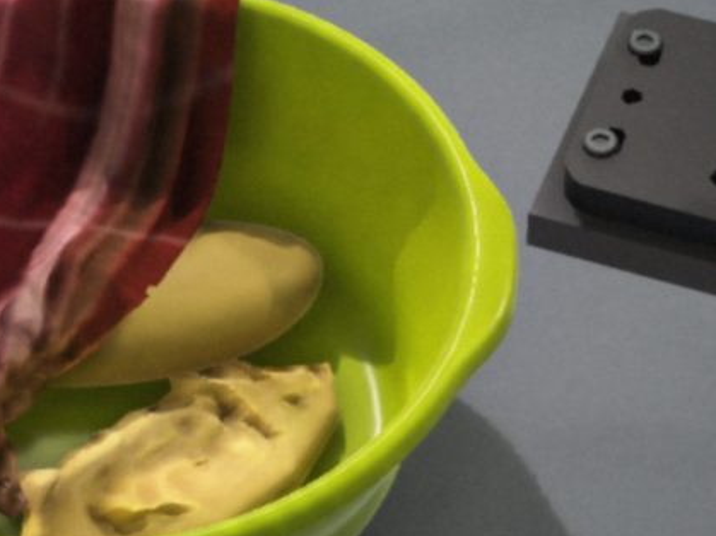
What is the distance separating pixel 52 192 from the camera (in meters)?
1.190

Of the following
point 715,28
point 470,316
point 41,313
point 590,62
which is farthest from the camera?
point 590,62

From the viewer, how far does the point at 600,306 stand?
1215 mm

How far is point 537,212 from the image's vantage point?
31.74 inches

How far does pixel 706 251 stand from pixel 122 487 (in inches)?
15.51

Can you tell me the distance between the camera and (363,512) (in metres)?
1.120

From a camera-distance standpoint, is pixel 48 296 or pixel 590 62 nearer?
pixel 48 296

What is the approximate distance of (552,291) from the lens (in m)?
1.221

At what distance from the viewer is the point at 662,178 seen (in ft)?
2.625

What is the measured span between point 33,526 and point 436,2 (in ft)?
1.024

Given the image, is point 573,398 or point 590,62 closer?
point 573,398

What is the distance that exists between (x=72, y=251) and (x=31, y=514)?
0.099 meters

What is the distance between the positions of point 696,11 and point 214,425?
301 millimetres

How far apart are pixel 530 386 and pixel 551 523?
0.063 m

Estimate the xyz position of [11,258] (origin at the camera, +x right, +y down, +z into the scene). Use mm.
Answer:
(-129, -4, 1173)

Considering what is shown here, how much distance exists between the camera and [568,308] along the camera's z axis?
1.215m

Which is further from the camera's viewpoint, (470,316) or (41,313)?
(41,313)

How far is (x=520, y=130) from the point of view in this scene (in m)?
1.273

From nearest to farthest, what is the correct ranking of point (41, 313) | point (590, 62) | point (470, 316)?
point (470, 316) → point (41, 313) → point (590, 62)

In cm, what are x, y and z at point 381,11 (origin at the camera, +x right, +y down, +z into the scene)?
(1.0, -10.8, 131.5)

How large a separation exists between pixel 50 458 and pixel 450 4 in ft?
0.919

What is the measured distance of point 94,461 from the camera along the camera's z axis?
115.1 cm

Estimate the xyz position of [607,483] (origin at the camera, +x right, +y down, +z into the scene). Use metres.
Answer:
(0.093, 0.080, 1.162)
